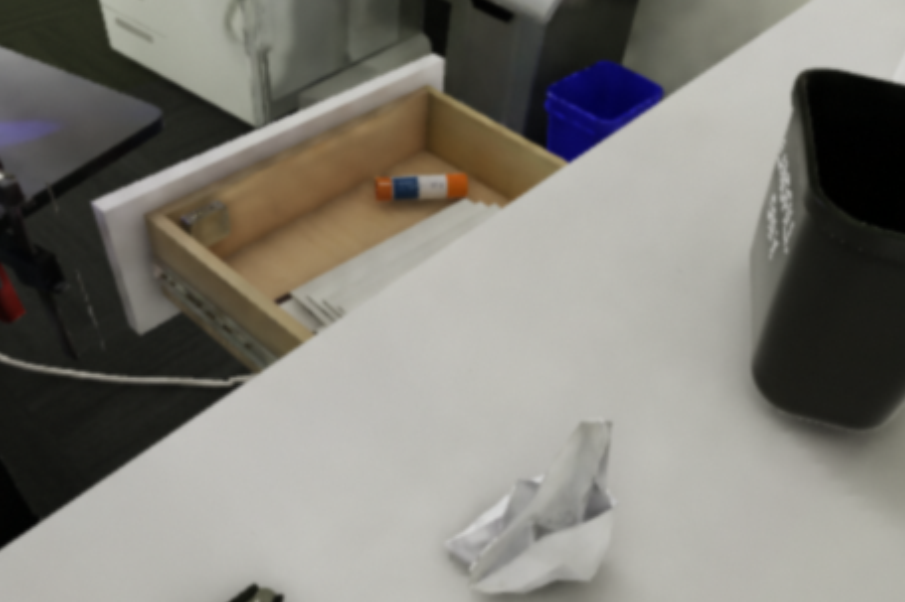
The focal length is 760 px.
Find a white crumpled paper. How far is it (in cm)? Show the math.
Location: (555, 547)
Opposite edges: (517, 480), (596, 569)
Apparent size = √((596 − 517)² + (569 − 480)²) = 119 px
Physical size ≈ 5.7 cm
Distance from the camera = focal length × physical size ÷ apparent size = 760 × 5.7 ÷ 119 = 36.4 cm
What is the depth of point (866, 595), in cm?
41.9
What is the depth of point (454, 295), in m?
0.55
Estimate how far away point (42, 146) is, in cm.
72.2
